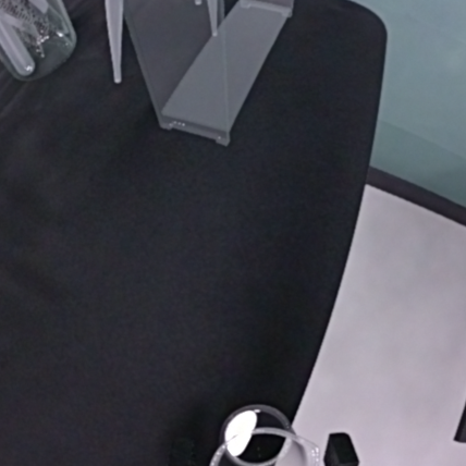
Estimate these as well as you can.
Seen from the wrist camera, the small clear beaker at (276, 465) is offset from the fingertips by 0.9 cm to the right.
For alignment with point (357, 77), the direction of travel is right.
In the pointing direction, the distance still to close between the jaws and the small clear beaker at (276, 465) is 1.9 cm.
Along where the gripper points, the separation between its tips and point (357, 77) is 12.7 cm.
